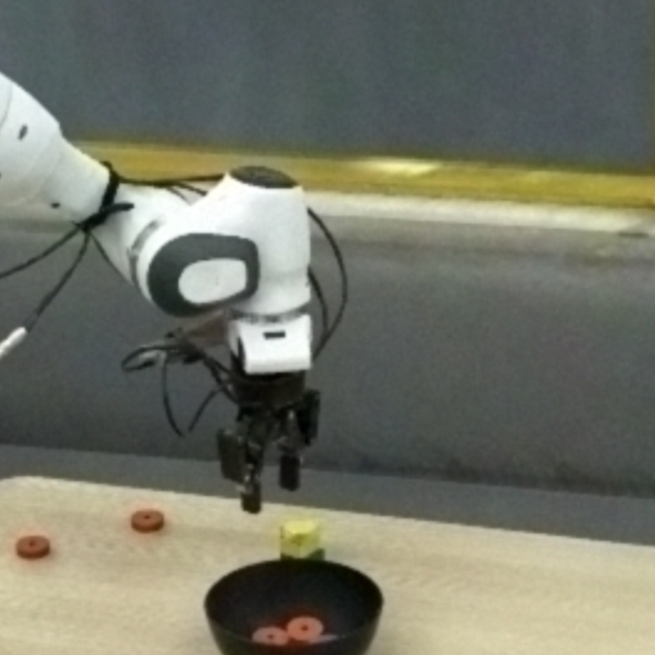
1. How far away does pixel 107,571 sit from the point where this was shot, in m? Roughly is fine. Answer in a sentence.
It's 2.6m away.
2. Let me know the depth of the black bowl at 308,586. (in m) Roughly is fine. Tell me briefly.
Around 2.5m.
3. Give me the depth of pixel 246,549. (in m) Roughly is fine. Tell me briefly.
Around 2.6m.
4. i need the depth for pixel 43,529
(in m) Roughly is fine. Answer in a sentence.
Pixel 43,529 sits about 2.7m away.
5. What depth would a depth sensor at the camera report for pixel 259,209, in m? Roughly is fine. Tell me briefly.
Looks like 2.4m.
